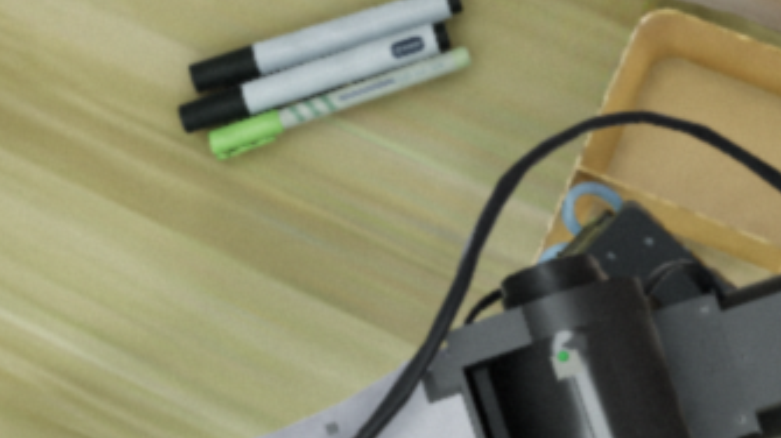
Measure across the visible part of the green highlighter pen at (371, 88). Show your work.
Real size ≈ 10.3 cm
Endpoints: (280, 120), (468, 55)
Size in pixels = √((468 − 280)² + (120 − 55)²) = 199 px
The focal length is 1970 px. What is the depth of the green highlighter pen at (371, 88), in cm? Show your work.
Depth = focal length × real size / size in pixels = 1970 × 10.3 / 199 = 102.0 cm
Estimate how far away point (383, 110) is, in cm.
102.2
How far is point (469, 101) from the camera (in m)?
1.01
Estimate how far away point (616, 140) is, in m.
0.99
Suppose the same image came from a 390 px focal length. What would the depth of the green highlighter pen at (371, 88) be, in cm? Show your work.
Depth = focal length × real size / size in pixels = 390 × 10.3 / 199 = 20.2 cm
